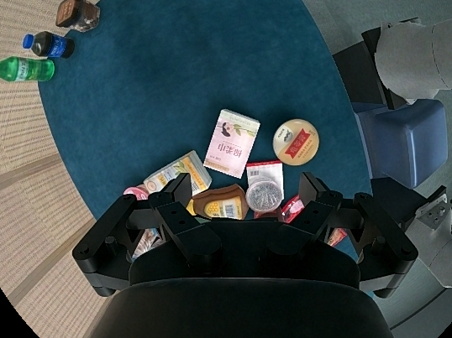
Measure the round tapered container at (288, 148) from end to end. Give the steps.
Actual span ≈ 7.6 cm
Endpoints: (296, 118), (296, 165)
Apparent span = 165 − 118 = 47 px
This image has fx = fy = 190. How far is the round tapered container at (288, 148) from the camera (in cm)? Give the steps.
Depth = focal length × actual span / apparent span = 190 × 7.6 / 47 = 30.7 cm
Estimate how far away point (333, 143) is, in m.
0.343
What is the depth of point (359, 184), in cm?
36.0
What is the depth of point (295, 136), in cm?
29.4
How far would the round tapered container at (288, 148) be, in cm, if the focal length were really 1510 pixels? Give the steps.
Depth = focal length × actual span / apparent span = 1510 × 7.6 / 47 = 244.2 cm
